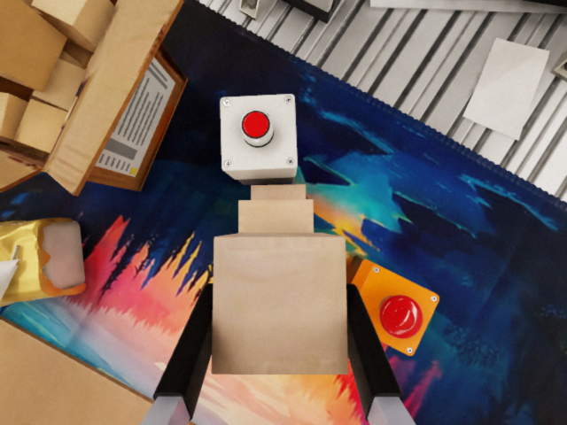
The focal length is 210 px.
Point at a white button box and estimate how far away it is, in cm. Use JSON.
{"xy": [273, 141], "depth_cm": 20.0}
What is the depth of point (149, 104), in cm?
24.4
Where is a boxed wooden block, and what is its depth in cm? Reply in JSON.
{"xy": [47, 127], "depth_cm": 17.9}
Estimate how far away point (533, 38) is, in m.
0.283
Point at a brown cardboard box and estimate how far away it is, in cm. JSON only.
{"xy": [103, 152], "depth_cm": 21.4}
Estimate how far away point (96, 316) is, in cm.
28.1
